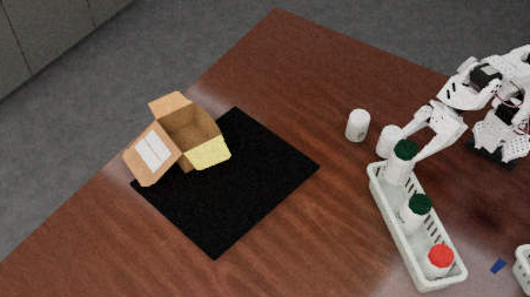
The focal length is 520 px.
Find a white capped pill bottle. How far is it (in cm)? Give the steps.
Pixel: (357, 115)
Endpoints: (353, 141), (361, 109)
Span in the image = sqrt((361 - 353)^2 + (141 - 109)^2) = 33 px
Actual span: about 6.8 cm
Distance = focal length * actual span / span in the image = 520 * 6.8 / 33 = 107.2 cm
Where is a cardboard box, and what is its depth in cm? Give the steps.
Pixel: (170, 147)
Endpoints: (124, 159), (213, 119)
Span in the image = sqrt((213 - 124)^2 + (159 - 119)^2) = 98 px
Actual span: about 19.5 cm
Distance = focal length * actual span / span in the image = 520 * 19.5 / 98 = 103.5 cm
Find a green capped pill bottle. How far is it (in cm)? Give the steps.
Pixel: (391, 171)
Endpoints: (393, 184), (409, 139)
Span in the image = sqrt((409 - 393)^2 + (184 - 139)^2) = 48 px
Actual span: about 8.4 cm
Distance = focal length * actual span / span in the image = 520 * 8.4 / 48 = 91.0 cm
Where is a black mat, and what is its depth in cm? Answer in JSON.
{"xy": [226, 187], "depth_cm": 100.5}
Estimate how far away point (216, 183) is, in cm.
101.1
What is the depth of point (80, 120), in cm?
220.6
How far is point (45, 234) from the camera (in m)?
0.956
